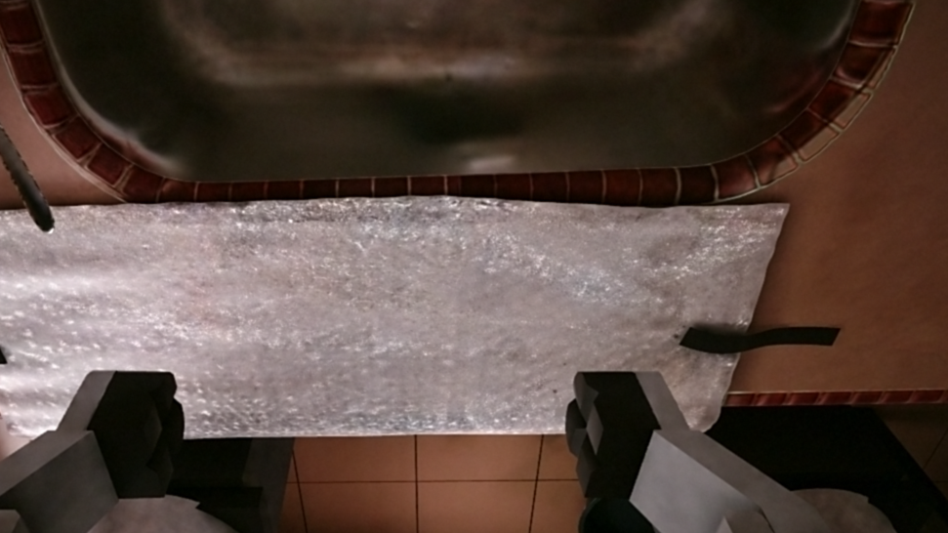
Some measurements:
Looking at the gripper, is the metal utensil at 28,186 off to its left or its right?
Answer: Left
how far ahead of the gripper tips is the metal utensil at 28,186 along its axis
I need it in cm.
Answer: 19.6 cm
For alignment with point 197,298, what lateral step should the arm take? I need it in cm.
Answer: 11.2 cm to the left
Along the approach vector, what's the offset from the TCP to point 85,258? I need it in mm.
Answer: 240 mm
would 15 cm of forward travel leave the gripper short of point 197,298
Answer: Yes
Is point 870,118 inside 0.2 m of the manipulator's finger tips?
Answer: No
